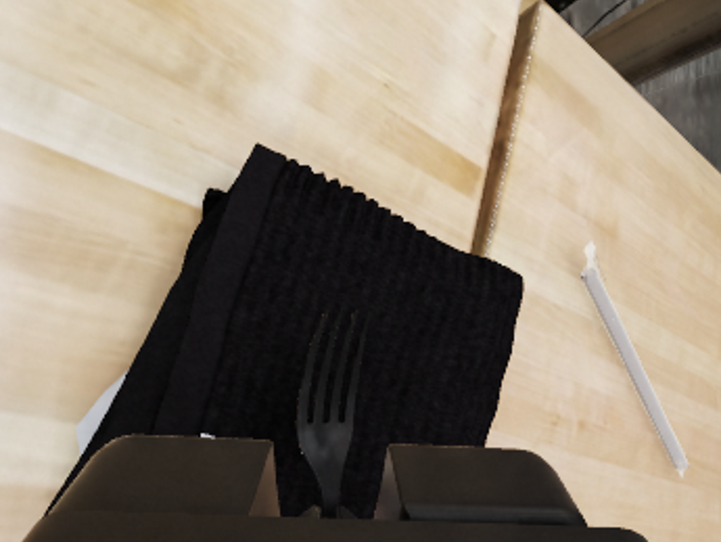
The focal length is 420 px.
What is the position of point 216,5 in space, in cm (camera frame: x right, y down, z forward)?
(-7.4, -13.5, 22.0)

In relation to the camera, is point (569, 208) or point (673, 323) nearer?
point (569, 208)

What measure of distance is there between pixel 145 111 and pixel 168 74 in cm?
2.3

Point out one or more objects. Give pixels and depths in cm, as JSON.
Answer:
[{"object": "long thin packet", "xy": [623, 352], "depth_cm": 34.7}, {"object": "black fork", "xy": [337, 436], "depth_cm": 15.4}]

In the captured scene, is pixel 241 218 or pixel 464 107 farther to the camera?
pixel 464 107

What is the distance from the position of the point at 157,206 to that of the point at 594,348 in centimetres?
33.6

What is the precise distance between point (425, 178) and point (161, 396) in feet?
0.651

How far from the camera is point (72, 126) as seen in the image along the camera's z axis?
18.2 cm

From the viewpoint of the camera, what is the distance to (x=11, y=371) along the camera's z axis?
16.2 cm

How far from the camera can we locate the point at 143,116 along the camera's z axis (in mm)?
197

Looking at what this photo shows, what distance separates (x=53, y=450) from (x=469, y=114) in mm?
305

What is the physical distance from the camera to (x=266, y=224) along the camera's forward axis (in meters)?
0.185

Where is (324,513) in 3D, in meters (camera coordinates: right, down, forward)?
(-0.012, 0.084, 0.141)

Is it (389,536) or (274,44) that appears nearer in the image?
(389,536)

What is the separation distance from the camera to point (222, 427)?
0.549ft

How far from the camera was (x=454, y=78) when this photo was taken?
29.9 centimetres

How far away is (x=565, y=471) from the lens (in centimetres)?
31.2

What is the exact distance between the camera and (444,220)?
281mm
